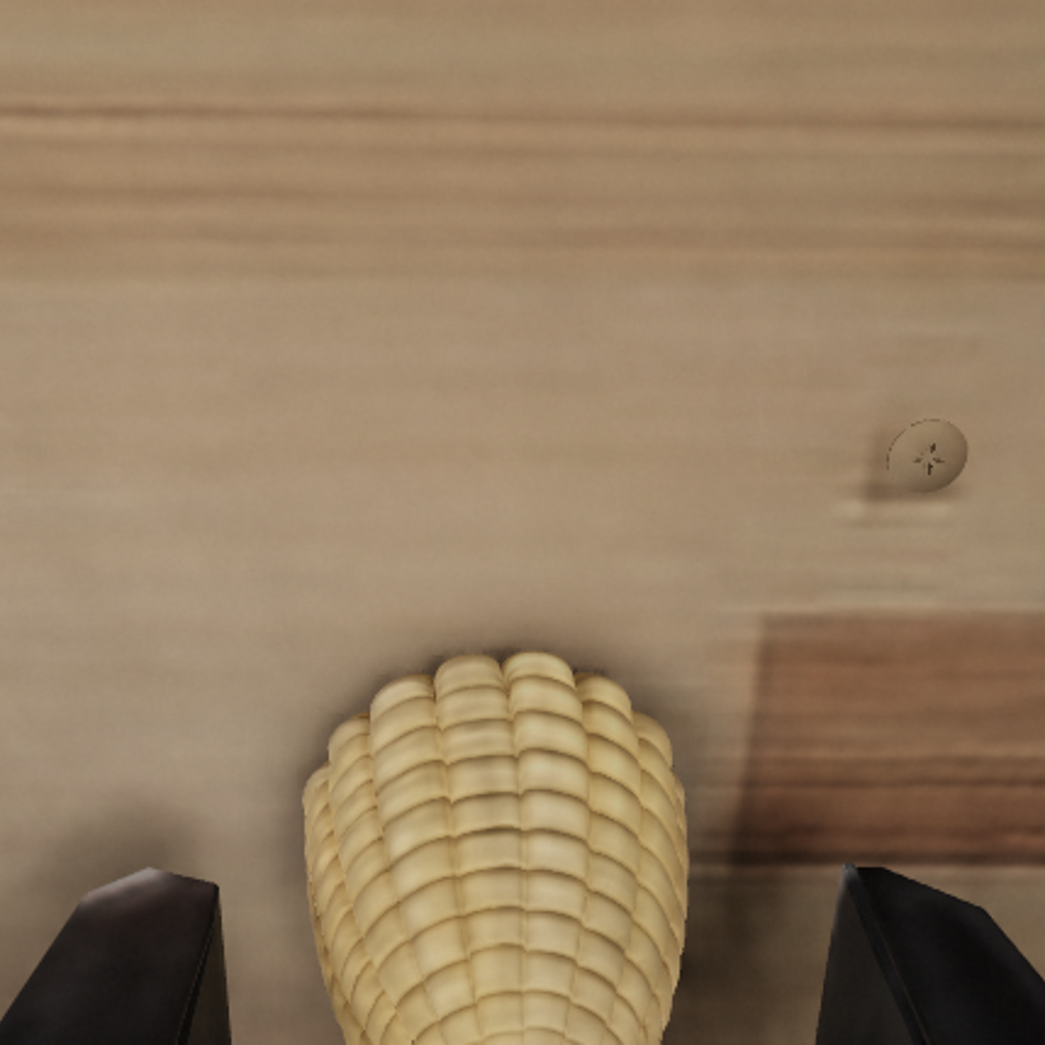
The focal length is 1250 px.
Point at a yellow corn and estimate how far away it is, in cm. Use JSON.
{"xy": [468, 890], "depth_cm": 9.5}
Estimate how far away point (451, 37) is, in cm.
9.6
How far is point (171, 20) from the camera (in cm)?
9.5
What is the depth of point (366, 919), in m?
0.099
